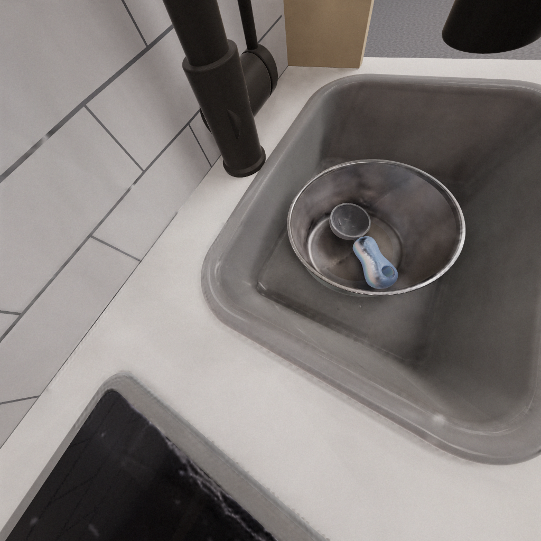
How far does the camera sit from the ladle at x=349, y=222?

7.5 inches

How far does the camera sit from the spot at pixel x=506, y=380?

3.4 inches

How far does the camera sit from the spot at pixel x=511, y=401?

3.2 inches

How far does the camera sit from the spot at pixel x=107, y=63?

3.6 inches

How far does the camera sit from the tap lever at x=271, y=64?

5.1 inches

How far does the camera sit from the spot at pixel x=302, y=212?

7.1 inches

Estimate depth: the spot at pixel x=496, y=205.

5.6 inches

